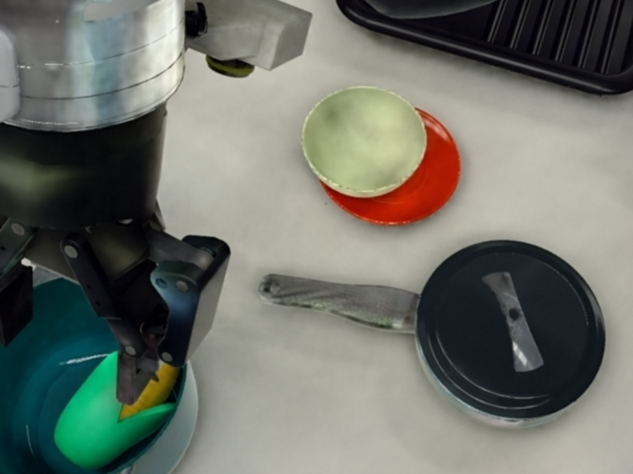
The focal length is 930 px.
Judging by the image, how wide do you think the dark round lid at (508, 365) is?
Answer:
11.3 cm
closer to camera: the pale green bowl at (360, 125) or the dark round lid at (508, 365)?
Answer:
That's the dark round lid.
